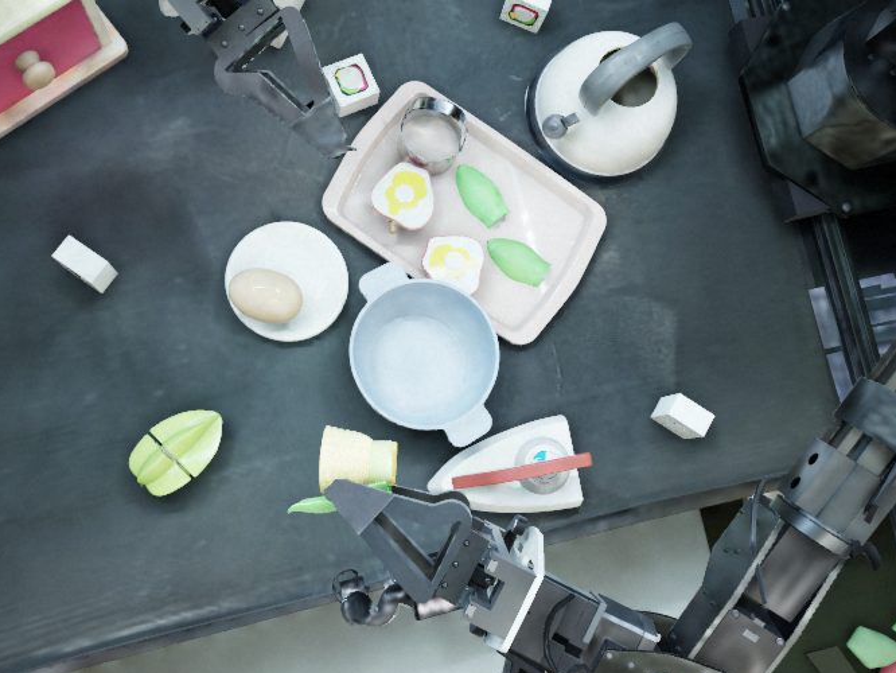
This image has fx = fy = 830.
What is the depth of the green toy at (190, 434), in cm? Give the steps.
Actual size ≈ 4.8 cm
Edges: (171, 454), (214, 412)
Size in pixels = √((214 - 171)² + (454 - 412)²) = 60 px
Depth = focal length · actual size / size in pixels = 830 · 4.8 / 60 = 66.4 cm
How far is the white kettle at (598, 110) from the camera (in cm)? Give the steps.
Actual size ≈ 12.6 cm
Edges: (582, 182), (617, 31)
Size in pixels = √((617 - 582)² + (182 - 31)²) = 155 px
Depth = focal length · actual size / size in pixels = 830 · 12.6 / 155 = 67.5 cm
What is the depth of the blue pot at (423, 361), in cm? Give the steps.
Actual size ≈ 12.2 cm
Edges: (352, 327), (494, 380)
Size in pixels = √((494 - 352)² + (380 - 327)²) = 152 px
Depth = focal length · actual size / size in pixels = 830 · 12.2 / 152 = 66.6 cm
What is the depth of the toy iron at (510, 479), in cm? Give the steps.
Actual size ≈ 6.8 cm
Edges: (501, 432), (517, 512)
Size in pixels = √((517 - 501)² + (512 - 432)²) = 82 px
Depth = focal length · actual size / size in pixels = 830 · 6.8 / 82 = 68.8 cm
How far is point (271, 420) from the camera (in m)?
0.680
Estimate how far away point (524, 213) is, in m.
0.730
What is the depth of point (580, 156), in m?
0.716
